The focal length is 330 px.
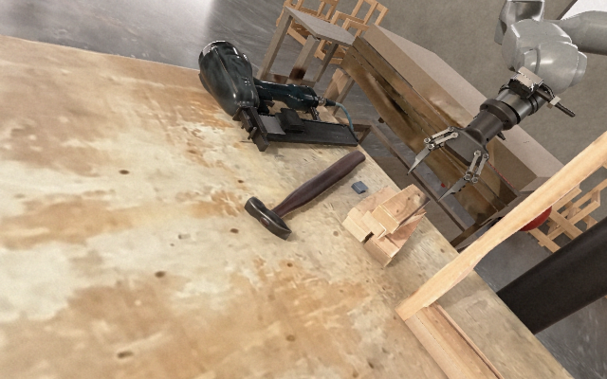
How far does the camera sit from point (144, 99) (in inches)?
23.76

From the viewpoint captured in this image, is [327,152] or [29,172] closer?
[29,172]

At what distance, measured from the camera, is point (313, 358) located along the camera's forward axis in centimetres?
39.1

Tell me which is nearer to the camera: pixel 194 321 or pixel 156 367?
pixel 156 367

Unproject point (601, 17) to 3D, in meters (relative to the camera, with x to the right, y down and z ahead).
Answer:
(0.654, -0.378, 0.734)

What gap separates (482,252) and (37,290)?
0.480 meters

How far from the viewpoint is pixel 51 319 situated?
0.983 feet

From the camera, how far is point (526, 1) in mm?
794

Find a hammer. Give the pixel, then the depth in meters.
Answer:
[355,156], 0.789 meters

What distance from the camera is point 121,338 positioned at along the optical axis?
0.315m

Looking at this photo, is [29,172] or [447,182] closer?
[29,172]

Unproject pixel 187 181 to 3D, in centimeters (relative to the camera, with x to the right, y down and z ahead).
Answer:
(-17.5, -1.2, 50.5)

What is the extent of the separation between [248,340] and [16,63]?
54.5 cm

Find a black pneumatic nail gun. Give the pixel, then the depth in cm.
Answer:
(248,95), 66.1 cm

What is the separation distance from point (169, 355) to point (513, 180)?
1.384 metres

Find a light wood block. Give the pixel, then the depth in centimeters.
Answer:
(390,208), 54.0 centimeters

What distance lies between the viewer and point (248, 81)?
0.678 metres

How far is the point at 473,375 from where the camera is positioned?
438mm

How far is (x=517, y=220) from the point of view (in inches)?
15.22

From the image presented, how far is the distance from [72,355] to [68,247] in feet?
0.377
